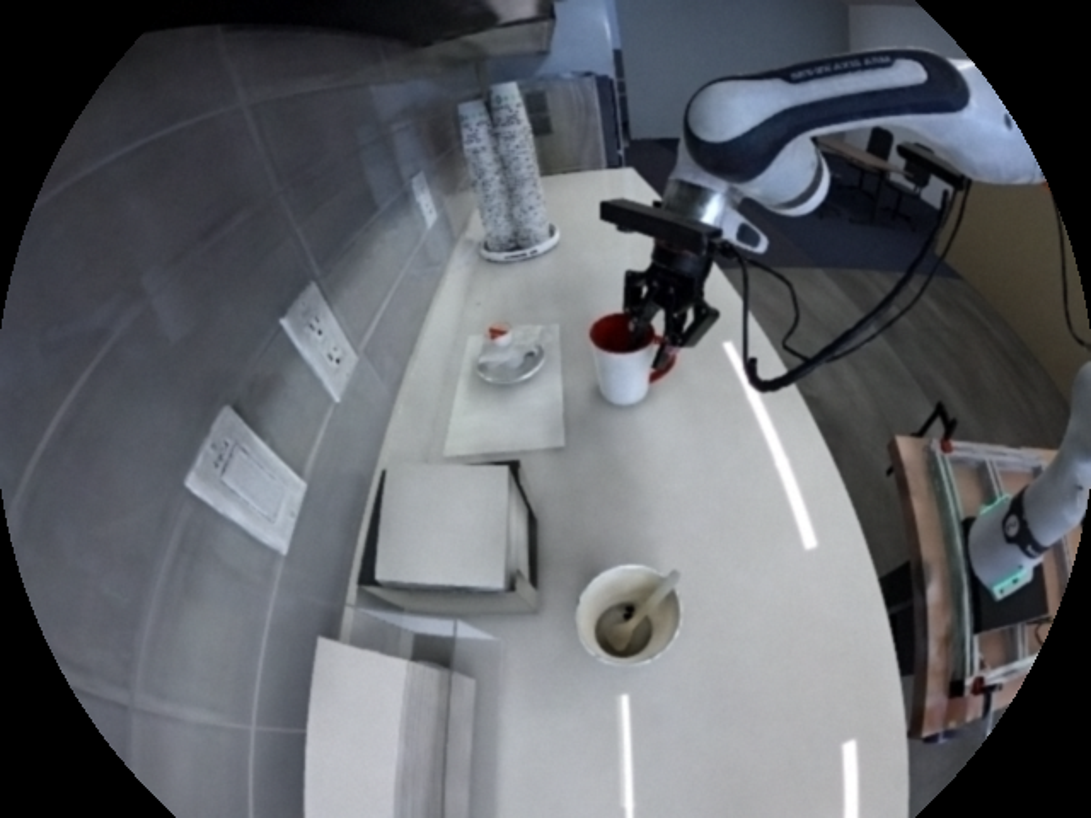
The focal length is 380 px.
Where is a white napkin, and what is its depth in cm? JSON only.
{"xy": [498, 418], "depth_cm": 57.8}
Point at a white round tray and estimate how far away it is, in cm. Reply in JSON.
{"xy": [519, 251], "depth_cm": 90.0}
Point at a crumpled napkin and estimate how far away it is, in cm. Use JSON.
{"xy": [532, 336], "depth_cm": 60.8}
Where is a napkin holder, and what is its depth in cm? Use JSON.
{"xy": [529, 600], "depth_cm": 34.4}
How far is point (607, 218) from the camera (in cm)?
37.2
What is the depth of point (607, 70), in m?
1.406
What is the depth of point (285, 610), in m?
0.231
